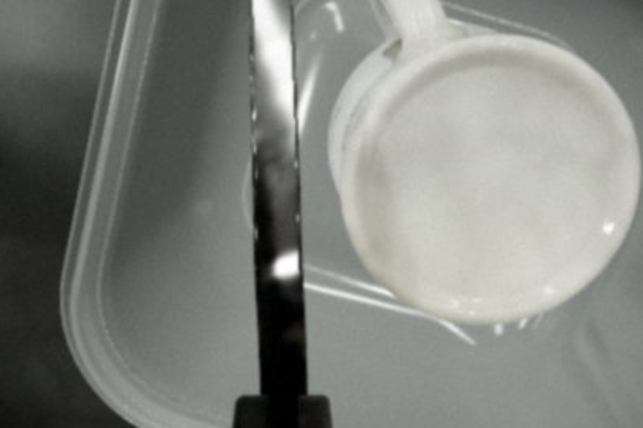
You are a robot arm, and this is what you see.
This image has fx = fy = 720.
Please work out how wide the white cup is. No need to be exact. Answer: 7 centimetres
